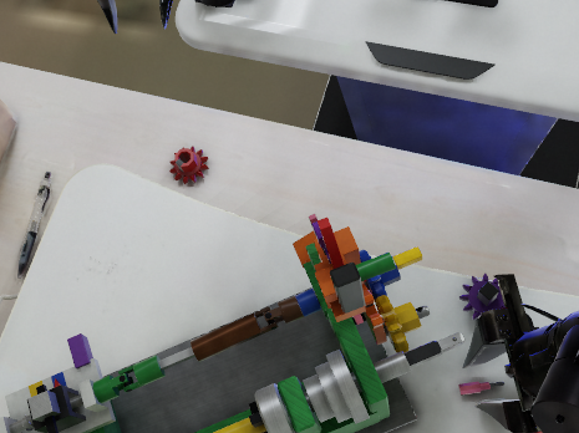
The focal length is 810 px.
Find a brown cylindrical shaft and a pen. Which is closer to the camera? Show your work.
Brown cylindrical shaft: at (285, 312), depth ~ 74.8 cm
Pen: at (40, 208), depth ~ 102.9 cm
Compare the depths: 74.8 < 102.9
Answer: brown cylindrical shaft
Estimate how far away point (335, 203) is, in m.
0.957
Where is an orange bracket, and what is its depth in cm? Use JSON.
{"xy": [346, 300], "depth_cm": 57.4}
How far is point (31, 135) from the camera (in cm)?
108.6
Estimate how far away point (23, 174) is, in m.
1.065
